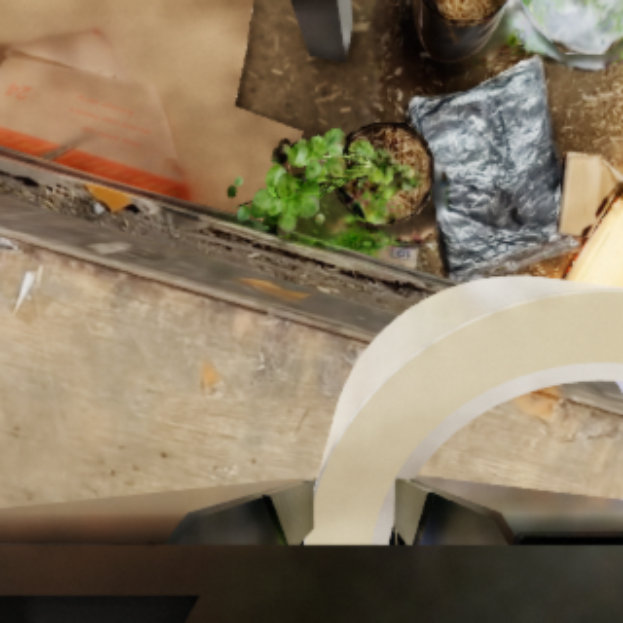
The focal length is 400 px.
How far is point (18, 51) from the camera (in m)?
0.427
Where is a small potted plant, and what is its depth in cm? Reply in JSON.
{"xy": [380, 185], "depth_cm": 37.4}
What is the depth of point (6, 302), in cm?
20.5
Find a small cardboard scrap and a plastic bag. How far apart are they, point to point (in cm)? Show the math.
Small cardboard scrap: pixel (586, 197), depth ≈ 46.0 cm
Plastic bag: pixel (477, 232), depth ≈ 47.1 cm
Offset across the image ≈ 12.7 cm
Depth offset = 47.1 - 46.0 = 1.1 cm
Distance = √(offset across the image² + depth offset²) = √(12.7² + 1.1²) = 12.7 cm
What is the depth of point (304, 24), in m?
0.383
